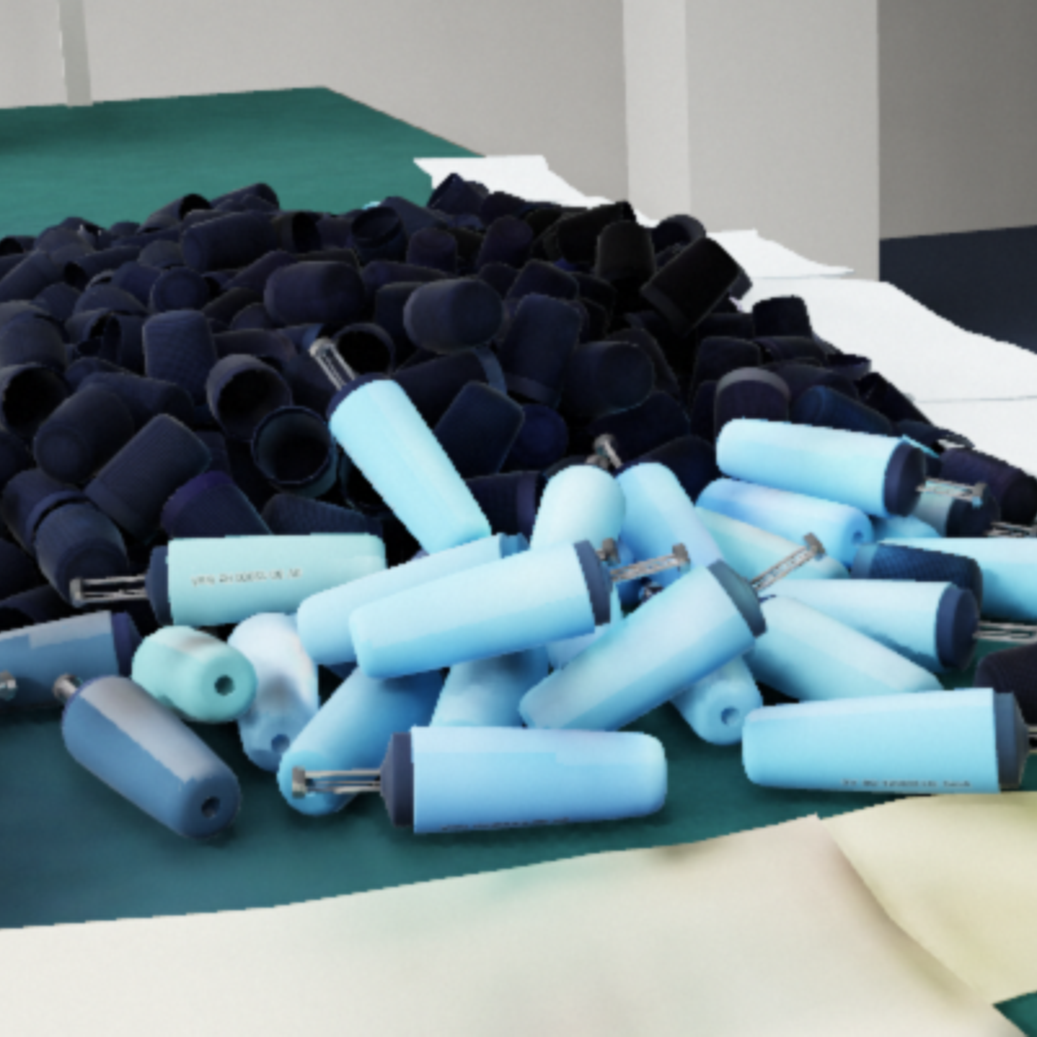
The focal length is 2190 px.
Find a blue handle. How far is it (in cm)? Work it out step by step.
Location: (438, 800)
Edge pixels: (292, 779), (667, 779)
Size in pixels = 667 - 292 = 375 px
Real size ≈ 12.7 cm
Depth = focal length * real size / size in pixels = 2190 * 12.7 / 375 = 74.2 cm
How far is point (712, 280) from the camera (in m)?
1.183
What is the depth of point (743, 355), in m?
1.105
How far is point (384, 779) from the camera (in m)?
0.742
